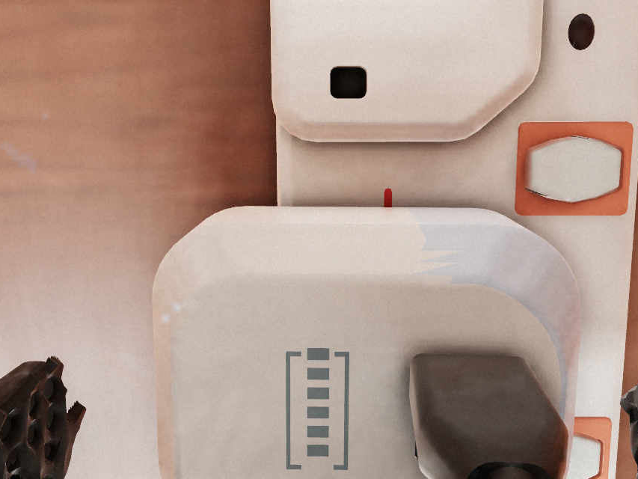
[INFO] depth of pixel (x=452, y=108): 10.8 centimetres
[INFO] pixel (x=613, y=80) depth estimate: 11.9 centimetres
[INFO] pixel (x=13, y=81) to pixel (x=452, y=108) dist: 9.4 centimetres
[INFO] range offset pixel (x=103, y=343) behind pixel (x=631, y=228): 3.2 centimetres
[INFO] camera range to pixel (x=215, y=200): 15.0 centimetres
[INFO] pixel (x=13, y=81) distance from viewpoint: 14.7 centimetres
[INFO] pixel (x=425, y=163) distance from viewpoint: 12.2 centimetres
